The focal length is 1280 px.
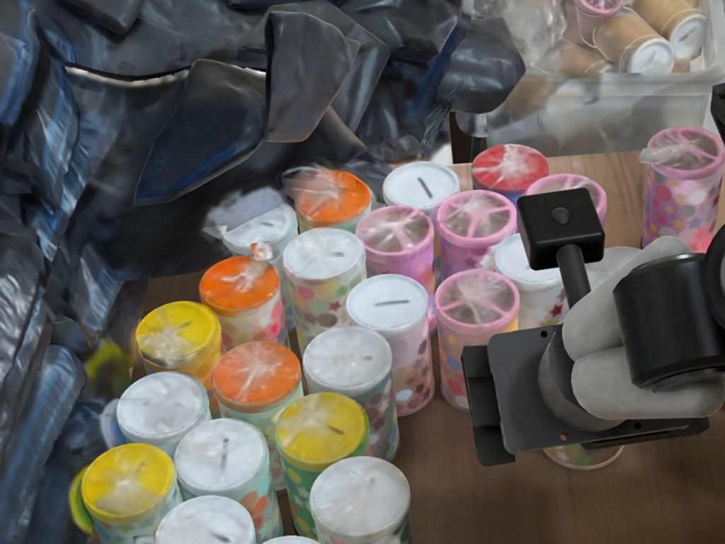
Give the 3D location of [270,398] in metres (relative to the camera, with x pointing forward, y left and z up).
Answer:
(0.861, 0.062, -0.085)

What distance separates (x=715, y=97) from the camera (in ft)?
2.511

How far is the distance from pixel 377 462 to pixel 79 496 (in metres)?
0.194

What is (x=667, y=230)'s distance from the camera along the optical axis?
1.034 meters

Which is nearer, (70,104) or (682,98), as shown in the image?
(70,104)

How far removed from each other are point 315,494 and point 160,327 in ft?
0.666

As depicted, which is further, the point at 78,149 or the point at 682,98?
the point at 682,98

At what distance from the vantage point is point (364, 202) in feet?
3.295

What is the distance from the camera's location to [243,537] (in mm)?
779

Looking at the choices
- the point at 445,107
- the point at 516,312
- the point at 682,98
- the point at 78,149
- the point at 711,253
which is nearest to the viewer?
the point at 711,253

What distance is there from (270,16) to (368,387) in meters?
0.274

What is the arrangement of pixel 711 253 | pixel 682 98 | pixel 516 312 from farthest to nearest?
pixel 682 98 → pixel 516 312 → pixel 711 253

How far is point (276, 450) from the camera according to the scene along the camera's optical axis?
89.1 cm

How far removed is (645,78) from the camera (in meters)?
1.504

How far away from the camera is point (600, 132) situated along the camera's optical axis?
158.6cm

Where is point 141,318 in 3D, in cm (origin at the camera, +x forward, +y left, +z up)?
(106.9, 18.5, -3.9)

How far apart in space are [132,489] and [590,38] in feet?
3.512

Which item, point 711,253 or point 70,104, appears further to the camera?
point 70,104

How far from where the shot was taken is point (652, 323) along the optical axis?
0.577 metres

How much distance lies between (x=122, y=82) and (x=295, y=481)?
37.0 centimetres

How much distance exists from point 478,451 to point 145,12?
0.560 metres

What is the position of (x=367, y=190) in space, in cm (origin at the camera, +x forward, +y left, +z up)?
(101.4, -0.4, 6.4)

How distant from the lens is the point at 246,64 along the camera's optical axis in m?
1.048
